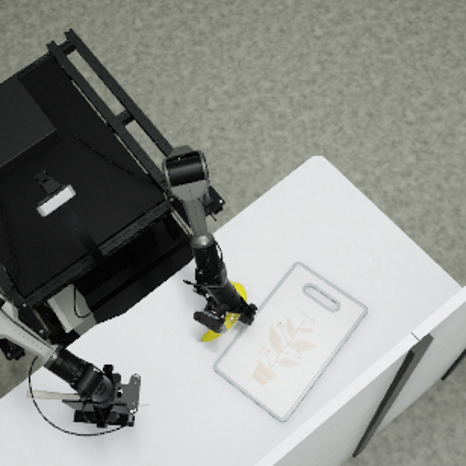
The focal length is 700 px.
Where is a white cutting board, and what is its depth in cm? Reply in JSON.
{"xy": [280, 380], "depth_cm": 175.0}
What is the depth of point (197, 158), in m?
1.532
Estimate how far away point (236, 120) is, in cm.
296.3
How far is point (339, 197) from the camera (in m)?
1.938
